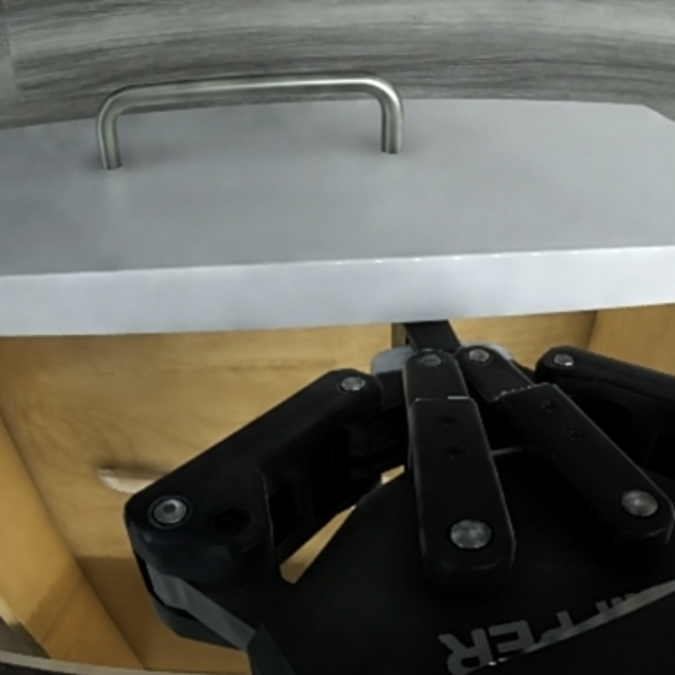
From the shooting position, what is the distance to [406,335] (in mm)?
149

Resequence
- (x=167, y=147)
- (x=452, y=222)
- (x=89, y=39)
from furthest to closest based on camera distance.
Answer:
1. (x=89, y=39)
2. (x=167, y=147)
3. (x=452, y=222)

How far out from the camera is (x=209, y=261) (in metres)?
0.14

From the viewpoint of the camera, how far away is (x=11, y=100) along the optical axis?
0.83m

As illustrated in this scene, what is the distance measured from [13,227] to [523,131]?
192mm

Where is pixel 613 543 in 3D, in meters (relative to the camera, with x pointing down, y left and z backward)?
(0.029, -0.038, -0.073)

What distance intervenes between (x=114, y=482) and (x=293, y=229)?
231 mm

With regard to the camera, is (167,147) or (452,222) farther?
(167,147)

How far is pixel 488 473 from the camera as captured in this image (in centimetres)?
8.5

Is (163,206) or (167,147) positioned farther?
(167,147)

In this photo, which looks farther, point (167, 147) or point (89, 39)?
point (89, 39)

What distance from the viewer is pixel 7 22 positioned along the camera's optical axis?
75.0 centimetres

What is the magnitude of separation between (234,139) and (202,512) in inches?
6.60

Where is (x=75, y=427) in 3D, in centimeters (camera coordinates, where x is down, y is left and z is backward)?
(5.3, 14.4, -30.4)

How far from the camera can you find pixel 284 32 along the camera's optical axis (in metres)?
0.81

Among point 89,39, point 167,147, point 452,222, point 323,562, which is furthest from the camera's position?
point 89,39

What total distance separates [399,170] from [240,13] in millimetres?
764

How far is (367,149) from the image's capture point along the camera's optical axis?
20.2cm

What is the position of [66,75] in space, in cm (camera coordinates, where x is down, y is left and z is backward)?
(-41.8, 44.0, -81.8)

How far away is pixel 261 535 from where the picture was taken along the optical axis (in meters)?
0.08

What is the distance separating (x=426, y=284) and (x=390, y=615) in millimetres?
88

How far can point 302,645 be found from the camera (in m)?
0.07

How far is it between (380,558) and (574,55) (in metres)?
1.00
